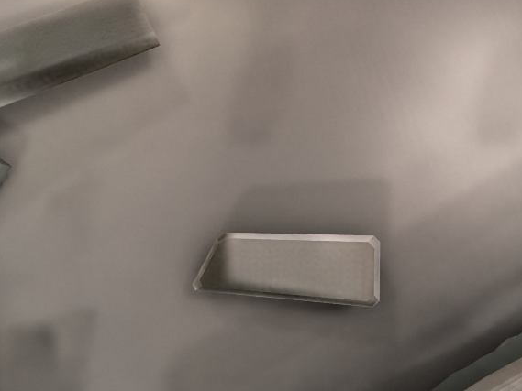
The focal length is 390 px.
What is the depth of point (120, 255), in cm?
13.7
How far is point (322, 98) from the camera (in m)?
0.147
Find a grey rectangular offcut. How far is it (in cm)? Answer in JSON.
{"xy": [105, 18], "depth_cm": 13.6}
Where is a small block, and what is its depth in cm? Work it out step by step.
Location: (263, 262)
Opposite edges: (207, 255), (379, 272)
Size in pixels = sqrt((379 - 207)^2 + (272 - 255)^2) = 173 px
Actual size ≈ 5.5 cm
Depth = focal length * actual size / size in pixels = 390 * 5.5 / 173 = 12.4 cm
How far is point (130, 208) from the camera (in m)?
0.139
